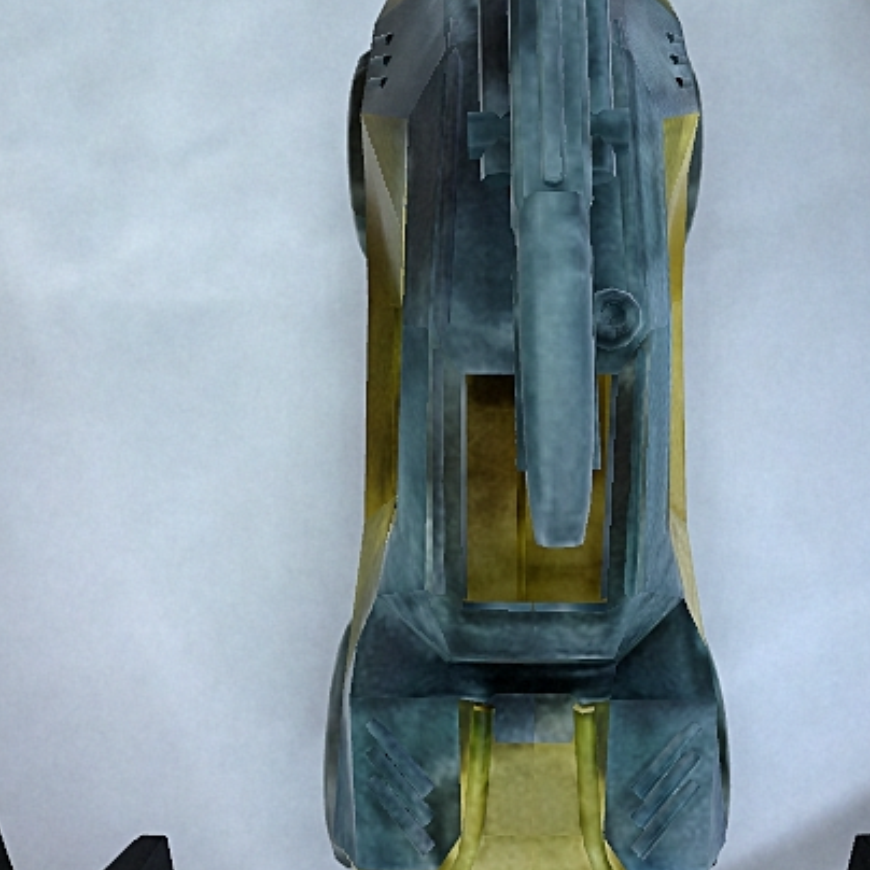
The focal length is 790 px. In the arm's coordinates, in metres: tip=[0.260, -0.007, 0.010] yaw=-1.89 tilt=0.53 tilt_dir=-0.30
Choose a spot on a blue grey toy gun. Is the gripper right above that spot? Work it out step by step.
Blue grey toy gun: pixel (530, 80)
Where the gripper would land: (508, 828)
Offset right in the image ≈ 0.001 m
Offset up in the image ≈ 0.086 m
Image right, in the arm's axes = (cos(yaw), sin(yaw)) = (cos(-1.89), sin(-1.89)) = (-0.314, -0.949)
Image up, in the arm's axes = (-sin(yaw), cos(yaw)) = (0.949, -0.314)
Move = offset right × image right + offset up × image up = 0.001 × (-0.314, -0.949) + 0.086 × (0.949, -0.314) = (0.081, -0.028) m
Goal = tip + move = (0.260, -0.007) + (0.081, -0.028) = (0.341, -0.035) m
Distance to move = √(0.081² + (-0.028)²) = 0.086 m
Lined up (within 0.02 m)? 0.086 ≥ 0.02, so no
